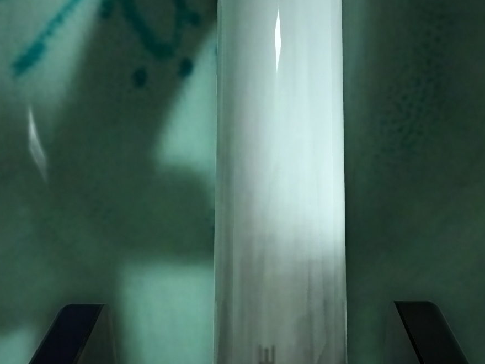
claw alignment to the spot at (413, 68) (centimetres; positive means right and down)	3.2, -3.9
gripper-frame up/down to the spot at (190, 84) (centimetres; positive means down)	-3.6
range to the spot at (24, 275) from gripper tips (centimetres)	5.1
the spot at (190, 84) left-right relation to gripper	left
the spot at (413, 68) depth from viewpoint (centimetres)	11.2
